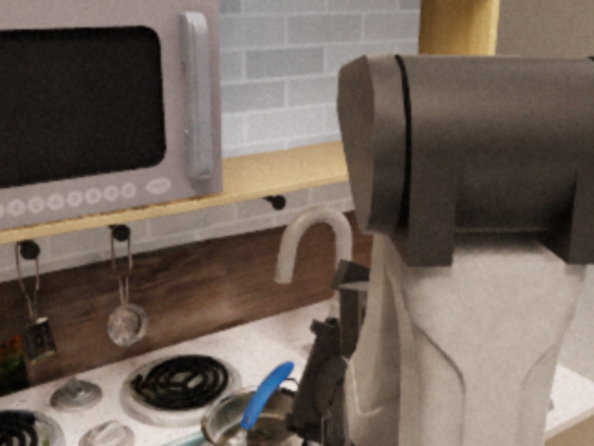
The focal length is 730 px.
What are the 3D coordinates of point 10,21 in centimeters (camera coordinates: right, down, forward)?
(-22.1, -15.6, 57.4)

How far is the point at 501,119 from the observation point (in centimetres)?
22.6

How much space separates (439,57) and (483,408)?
0.400 feet

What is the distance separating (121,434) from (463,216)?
58.6 cm

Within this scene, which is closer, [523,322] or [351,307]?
[523,322]

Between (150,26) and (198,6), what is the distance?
4.8 cm

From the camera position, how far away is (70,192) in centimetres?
63.9

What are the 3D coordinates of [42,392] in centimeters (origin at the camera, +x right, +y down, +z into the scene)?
(-28.2, 18.9, 82.9)

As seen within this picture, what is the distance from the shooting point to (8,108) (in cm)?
59.8

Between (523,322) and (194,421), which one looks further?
(194,421)

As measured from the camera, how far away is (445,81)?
0.23 meters

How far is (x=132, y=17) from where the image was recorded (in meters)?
0.62

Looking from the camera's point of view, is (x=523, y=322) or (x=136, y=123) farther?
(x=136, y=123)

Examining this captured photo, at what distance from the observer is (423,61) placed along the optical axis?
23.8 centimetres

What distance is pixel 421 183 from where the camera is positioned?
0.23 m

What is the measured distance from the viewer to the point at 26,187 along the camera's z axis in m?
0.62

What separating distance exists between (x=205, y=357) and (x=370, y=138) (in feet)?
2.19
